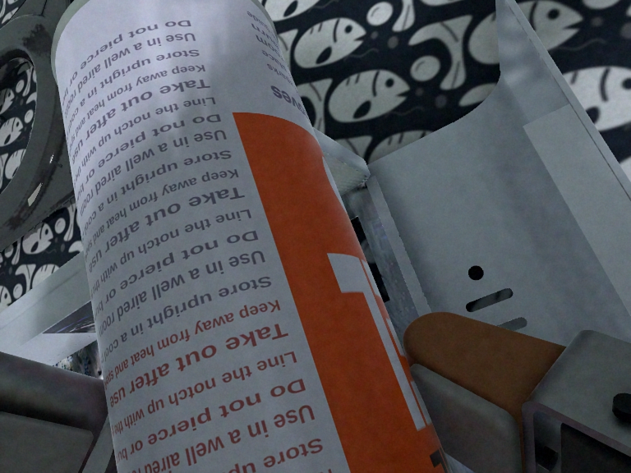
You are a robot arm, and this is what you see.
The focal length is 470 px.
Could you estimate how far pixel (x=361, y=316) is from the camera?
A: 216 millimetres B: 91 millimetres C: 140 millimetres D: 333 millimetres
Answer:
B: 91 millimetres
What's the camera depth reading for pixel (x=302, y=364)?
A: 79 millimetres B: 172 millimetres
Answer:
A: 79 millimetres
How far is pixel (x=523, y=388) from me, looking through this camera?
A: 42 millimetres B: 10 millimetres C: 86 millimetres D: 20 millimetres
Answer:
C: 86 millimetres
Would you say pixel (x=246, y=268) is behind pixel (x=183, y=13), depth-wise, from the camera's view?
A: No B: Yes
Answer:
A: No
Pixel (x=17, y=144) and pixel (x=112, y=422): which one is nearer to the camera?
A: pixel (x=17, y=144) B: pixel (x=112, y=422)
Answer:
B: pixel (x=112, y=422)
Find the real distance, not the image one, between pixel (x=112, y=422) and pixel (x=183, y=13).
A: 187 millimetres B: 90 millimetres C: 388 millimetres
Answer:
B: 90 millimetres
